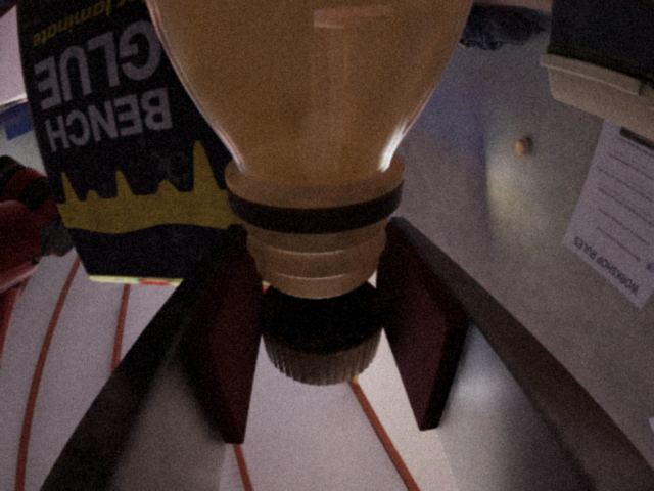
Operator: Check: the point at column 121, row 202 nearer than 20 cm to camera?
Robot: yes
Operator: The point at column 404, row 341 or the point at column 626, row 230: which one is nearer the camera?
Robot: Closer: the point at column 404, row 341
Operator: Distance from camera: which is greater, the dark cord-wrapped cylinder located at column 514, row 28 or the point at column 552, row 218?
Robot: The point at column 552, row 218, by depth.
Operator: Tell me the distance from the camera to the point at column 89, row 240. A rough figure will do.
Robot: It's 15 cm away.
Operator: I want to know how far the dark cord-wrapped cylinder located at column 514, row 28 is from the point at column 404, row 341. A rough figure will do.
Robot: My estimate is 60 cm.
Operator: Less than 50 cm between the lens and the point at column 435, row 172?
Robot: no
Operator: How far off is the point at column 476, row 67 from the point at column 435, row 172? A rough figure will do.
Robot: Somewhere around 32 cm.
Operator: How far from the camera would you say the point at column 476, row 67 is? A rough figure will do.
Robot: Approximately 57 cm.
